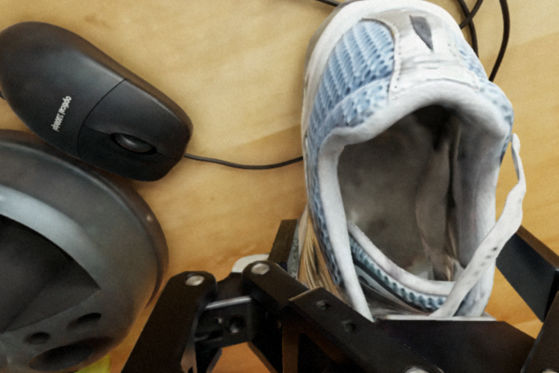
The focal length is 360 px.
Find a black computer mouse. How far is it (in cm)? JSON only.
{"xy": [44, 60], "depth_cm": 17.3}
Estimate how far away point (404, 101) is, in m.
0.10
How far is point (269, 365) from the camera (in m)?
0.10
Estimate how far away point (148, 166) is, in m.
0.21
